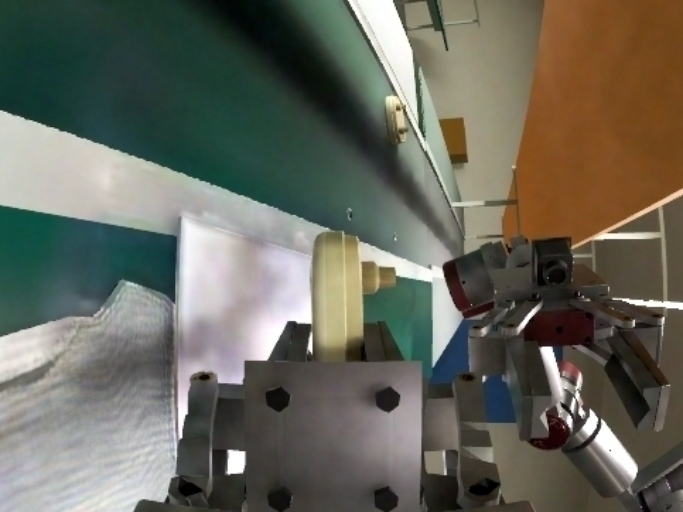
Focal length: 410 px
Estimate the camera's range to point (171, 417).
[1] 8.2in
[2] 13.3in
[1]
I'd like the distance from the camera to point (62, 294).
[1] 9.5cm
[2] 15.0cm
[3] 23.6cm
[2]
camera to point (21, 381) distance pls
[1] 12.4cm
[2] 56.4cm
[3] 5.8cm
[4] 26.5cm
[1]
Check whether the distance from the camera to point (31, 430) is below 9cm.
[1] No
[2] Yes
[1]
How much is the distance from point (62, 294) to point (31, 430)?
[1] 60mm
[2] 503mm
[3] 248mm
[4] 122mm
[1]
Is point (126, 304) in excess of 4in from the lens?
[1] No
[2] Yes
[2]
